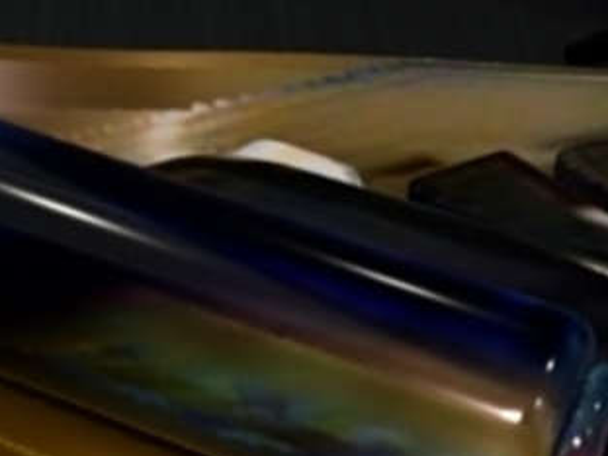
distance from camera to the spot at [141, 257]? No need to be exact. Tell me briefly.
Answer: The estimated depth of the spot at [141, 257] from the camera is 58 centimetres.
distance from camera to the spot at [173, 222]? No need to be exact. Tell me briefly.
Answer: The estimated depth of the spot at [173, 222] from the camera is 59 centimetres.
distance from camera to the spot at [417, 355]? No need to be exact. Tell me briefly.
Answer: The estimated depth of the spot at [417, 355] from the camera is 56 centimetres.
distance from camera to the spot at [479, 447]? No need to be exact. Tell me briefly.
Answer: The estimated depth of the spot at [479, 447] from the camera is 55 centimetres.
distance from camera to the spot at [296, 175]? No need to be exact. Tell me briefly.
Answer: The estimated depth of the spot at [296, 175] from the camera is 71 centimetres.
